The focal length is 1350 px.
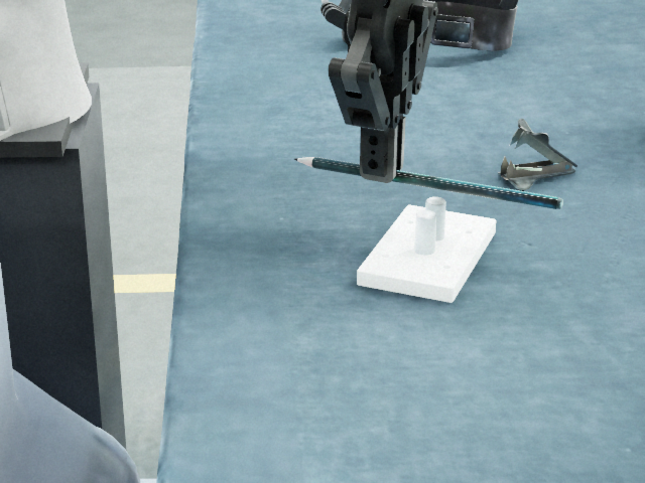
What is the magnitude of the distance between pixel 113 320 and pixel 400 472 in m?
0.602

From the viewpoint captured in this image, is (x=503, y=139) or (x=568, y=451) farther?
(x=503, y=139)

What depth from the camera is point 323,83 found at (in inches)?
44.09

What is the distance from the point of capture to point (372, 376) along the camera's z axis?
719 millimetres

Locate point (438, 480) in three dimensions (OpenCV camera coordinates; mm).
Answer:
(55, 113, 638)

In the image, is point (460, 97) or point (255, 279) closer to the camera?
point (255, 279)

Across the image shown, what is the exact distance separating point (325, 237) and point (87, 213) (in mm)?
254

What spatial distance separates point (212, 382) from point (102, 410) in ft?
1.397

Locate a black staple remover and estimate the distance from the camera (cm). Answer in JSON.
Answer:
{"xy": [553, 168], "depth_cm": 94.8}

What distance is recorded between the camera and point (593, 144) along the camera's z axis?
1.005 meters

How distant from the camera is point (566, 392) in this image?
2.316 feet

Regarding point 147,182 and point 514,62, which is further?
point 147,182

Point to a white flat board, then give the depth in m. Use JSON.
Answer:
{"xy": [421, 243], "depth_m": 0.819}

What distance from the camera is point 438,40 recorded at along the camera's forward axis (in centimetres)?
114.6

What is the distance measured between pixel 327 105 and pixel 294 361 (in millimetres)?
385

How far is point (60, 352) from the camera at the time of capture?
3.536 ft

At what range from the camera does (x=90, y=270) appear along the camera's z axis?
1.053m

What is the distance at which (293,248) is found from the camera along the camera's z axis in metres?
0.852

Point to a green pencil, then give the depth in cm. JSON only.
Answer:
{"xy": [433, 183], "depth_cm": 82.6}

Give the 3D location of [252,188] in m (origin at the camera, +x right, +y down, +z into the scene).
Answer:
(-0.048, -0.037, 0.932)
